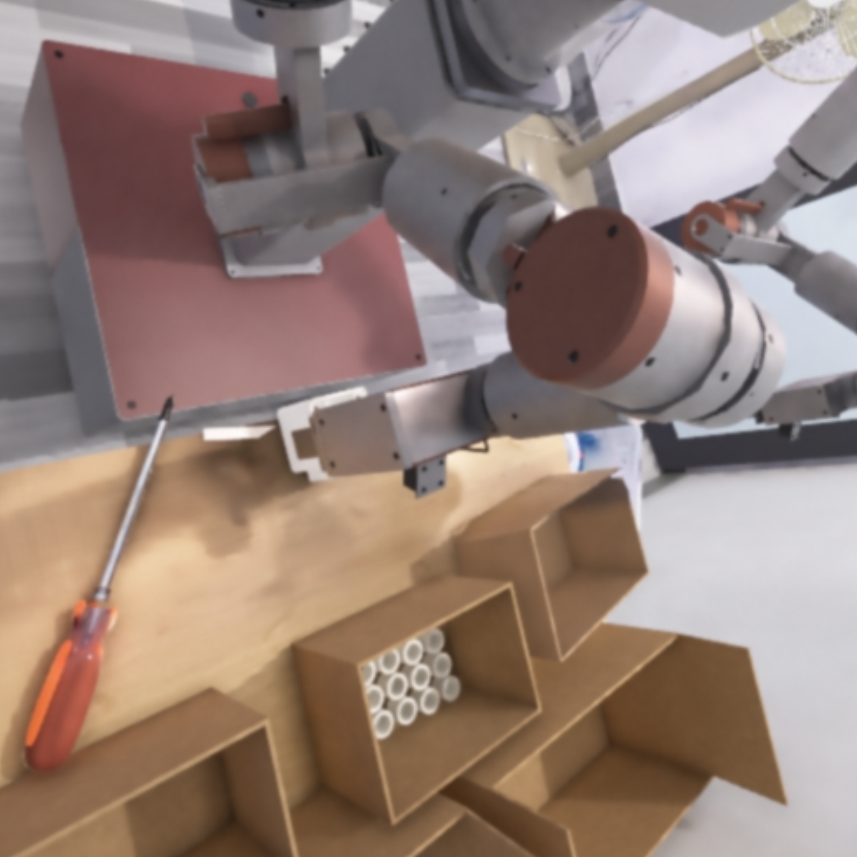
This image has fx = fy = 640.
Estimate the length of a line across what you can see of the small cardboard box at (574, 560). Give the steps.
Physical span ≈ 14.8 cm
Edges: (516, 492), (615, 607)
Span in the image = √((615 - 516)² + (607 - 492)²) = 152 px
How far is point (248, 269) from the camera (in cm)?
106.8
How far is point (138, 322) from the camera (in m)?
0.953
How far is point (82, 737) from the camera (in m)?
0.418
